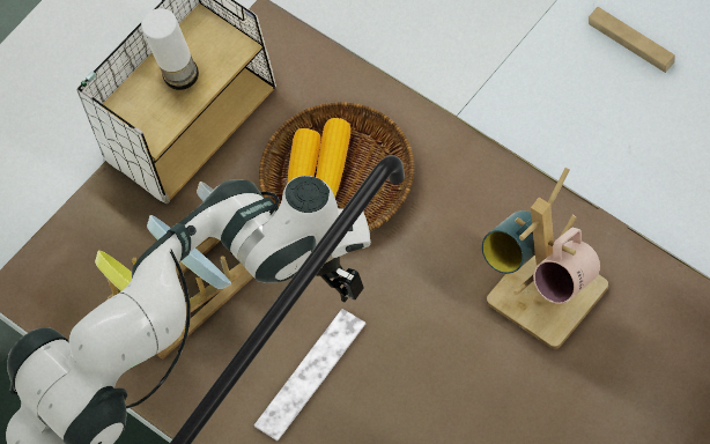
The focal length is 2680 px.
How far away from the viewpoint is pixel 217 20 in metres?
4.861

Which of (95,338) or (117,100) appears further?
(117,100)

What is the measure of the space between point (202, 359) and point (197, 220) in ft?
1.900

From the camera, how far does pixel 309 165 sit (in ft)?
15.820

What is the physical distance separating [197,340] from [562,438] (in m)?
0.673

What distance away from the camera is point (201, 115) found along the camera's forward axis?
4.939 m

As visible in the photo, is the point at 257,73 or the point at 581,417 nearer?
the point at 581,417

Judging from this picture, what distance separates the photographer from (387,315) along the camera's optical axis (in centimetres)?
472.7

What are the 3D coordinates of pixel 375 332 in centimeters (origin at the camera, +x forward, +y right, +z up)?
(471.4, 3.6, -19.4)

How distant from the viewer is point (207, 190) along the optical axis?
466.4 cm

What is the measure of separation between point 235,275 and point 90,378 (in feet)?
2.354

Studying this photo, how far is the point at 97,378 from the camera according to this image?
4.056 m

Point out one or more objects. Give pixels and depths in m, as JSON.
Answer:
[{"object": "pink mug", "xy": [559, 279], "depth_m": 4.580}, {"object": "wooden bar", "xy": [660, 54], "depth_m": 4.888}, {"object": "yellow corn", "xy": [333, 135], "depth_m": 4.836}, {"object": "flat rectangular slab", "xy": [307, 379], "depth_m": 4.678}, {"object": "light blue plate", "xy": [206, 268], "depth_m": 4.590}]

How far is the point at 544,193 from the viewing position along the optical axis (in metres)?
4.809

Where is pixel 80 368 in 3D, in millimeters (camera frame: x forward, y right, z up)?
(4060, -417, -222)

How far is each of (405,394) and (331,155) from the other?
470mm

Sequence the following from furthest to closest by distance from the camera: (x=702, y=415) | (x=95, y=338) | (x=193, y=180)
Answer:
(x=193, y=180), (x=702, y=415), (x=95, y=338)

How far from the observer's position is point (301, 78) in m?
4.968
